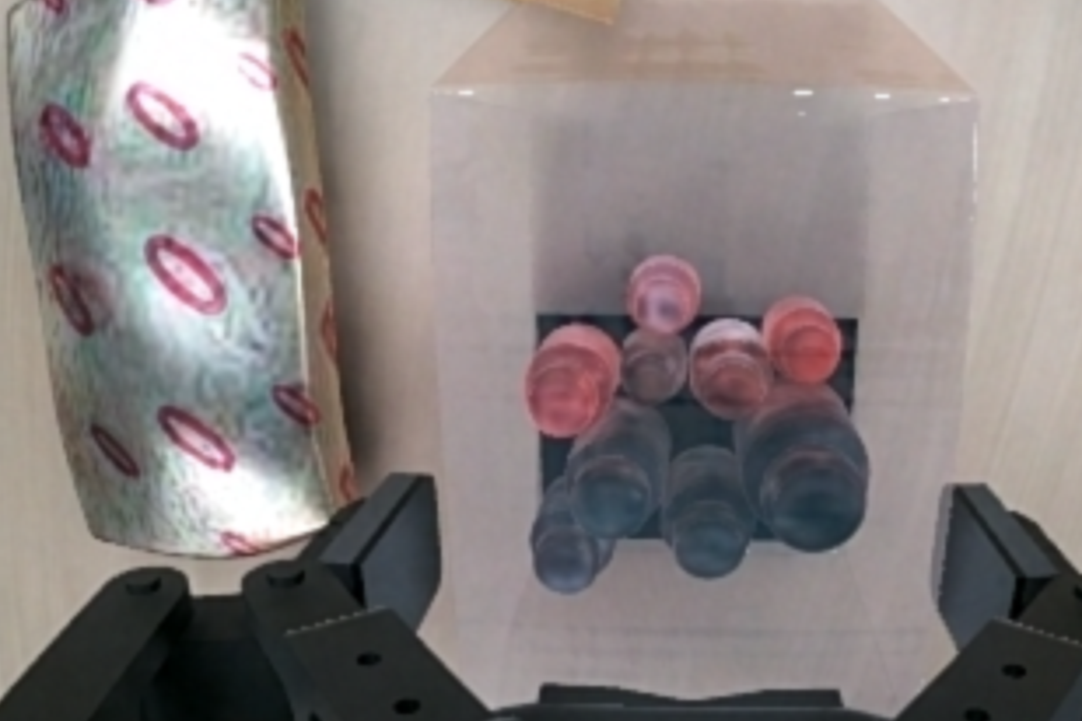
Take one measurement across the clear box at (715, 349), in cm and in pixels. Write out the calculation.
Physical span ≈ 7.9 cm
Edge pixels: (434, 345), (966, 354)
Span in the image = √((966 − 434)² + (354 − 345)²) = 532 px
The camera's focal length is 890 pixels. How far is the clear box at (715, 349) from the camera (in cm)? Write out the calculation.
Depth = focal length × physical span ÷ span in the image = 890 × 7.9 ÷ 532 = 13.2 cm
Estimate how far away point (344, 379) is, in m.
0.221
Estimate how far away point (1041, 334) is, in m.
0.210
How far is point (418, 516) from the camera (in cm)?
13.7
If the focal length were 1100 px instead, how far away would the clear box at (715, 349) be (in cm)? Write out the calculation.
Depth = focal length × physical span ÷ span in the image = 1100 × 7.9 ÷ 532 = 16.3 cm
